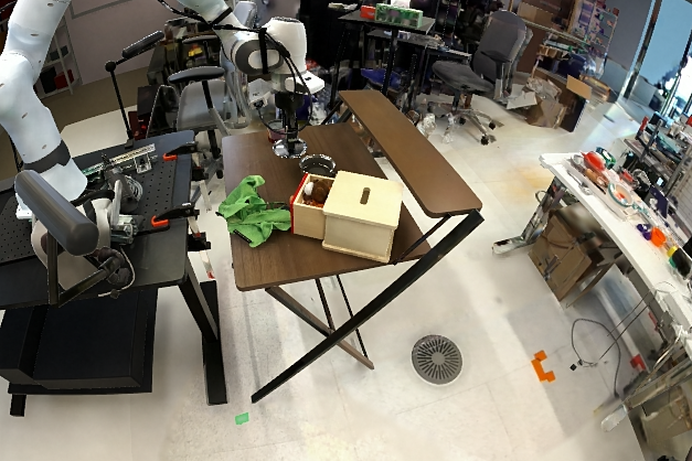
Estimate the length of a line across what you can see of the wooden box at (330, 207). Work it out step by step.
Real size ≈ 23.2 cm
Endpoints: (289, 198), (398, 224)
Apparent size = sqrt((398 - 289)^2 + (224 - 198)^2) = 112 px
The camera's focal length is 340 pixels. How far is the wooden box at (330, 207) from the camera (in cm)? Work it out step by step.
Distance from the camera = focal length * real size / apparent size = 340 * 23.2 / 112 = 70.4 cm
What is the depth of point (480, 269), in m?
1.602
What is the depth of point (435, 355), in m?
1.316
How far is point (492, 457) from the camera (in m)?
1.023
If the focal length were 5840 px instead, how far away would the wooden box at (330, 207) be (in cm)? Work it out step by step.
Distance from the camera = focal length * real size / apparent size = 5840 * 23.2 / 112 = 1209.7 cm
